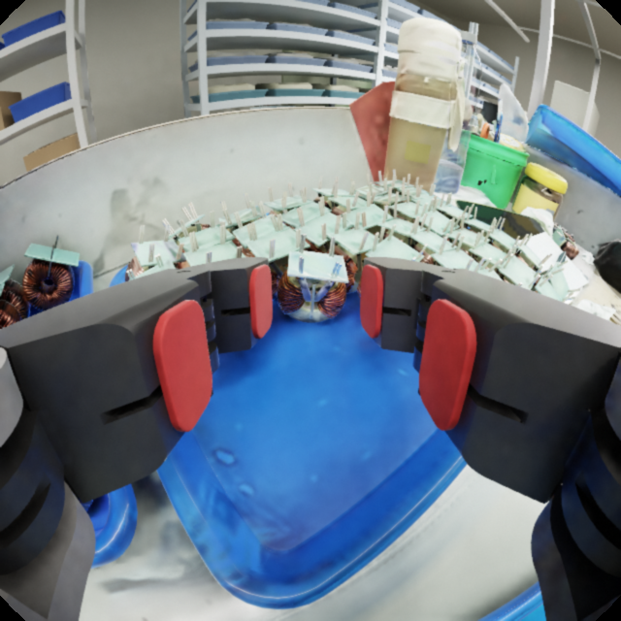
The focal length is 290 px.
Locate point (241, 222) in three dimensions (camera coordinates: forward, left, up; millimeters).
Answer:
(200, 50, 64)

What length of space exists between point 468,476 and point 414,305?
9.7cm

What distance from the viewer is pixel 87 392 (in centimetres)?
4.5

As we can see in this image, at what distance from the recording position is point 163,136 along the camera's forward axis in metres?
0.195

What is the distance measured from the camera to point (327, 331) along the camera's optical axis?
7.39 inches

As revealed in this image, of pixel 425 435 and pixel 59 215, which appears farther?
pixel 59 215

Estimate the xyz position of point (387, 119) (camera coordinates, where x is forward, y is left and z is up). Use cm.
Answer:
(30.6, -9.8, 24.3)

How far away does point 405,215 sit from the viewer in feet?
0.782

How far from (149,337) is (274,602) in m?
0.095

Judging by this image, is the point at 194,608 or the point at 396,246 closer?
the point at 194,608

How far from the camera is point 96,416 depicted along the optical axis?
47 millimetres

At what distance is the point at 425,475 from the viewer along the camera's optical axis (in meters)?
0.100

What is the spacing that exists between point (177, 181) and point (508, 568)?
1.186 ft

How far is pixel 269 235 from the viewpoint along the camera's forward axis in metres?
0.190

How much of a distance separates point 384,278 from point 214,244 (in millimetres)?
113

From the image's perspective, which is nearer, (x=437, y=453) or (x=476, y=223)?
(x=437, y=453)

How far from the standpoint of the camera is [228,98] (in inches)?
52.49
